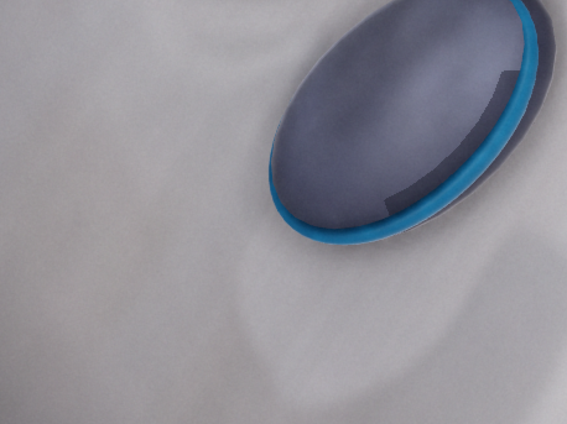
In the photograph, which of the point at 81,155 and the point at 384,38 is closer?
the point at 384,38

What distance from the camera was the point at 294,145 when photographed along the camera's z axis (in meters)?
0.287

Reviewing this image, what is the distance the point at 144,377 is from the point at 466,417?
0.112 metres

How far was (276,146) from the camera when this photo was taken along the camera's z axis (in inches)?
11.69

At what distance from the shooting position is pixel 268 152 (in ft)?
1.079

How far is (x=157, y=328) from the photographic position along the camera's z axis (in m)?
0.343

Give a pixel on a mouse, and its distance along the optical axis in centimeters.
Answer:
[451, 59], 26.3 centimeters

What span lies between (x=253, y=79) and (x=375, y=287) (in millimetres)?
81

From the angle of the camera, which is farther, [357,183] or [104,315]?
[104,315]

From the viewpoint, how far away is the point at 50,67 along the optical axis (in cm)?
37.9

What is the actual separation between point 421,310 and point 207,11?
12.7 centimetres

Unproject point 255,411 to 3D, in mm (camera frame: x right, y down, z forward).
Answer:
(-8, 62, 322)

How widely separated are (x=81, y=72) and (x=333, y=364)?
0.471 feet

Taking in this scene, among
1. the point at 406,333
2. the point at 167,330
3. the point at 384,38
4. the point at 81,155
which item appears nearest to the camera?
the point at 384,38

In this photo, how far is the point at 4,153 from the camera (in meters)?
0.386

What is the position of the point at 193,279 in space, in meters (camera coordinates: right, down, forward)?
(-0.029, 0.022, 0.338)

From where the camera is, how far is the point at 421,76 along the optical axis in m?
0.265

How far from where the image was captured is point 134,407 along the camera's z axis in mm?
345
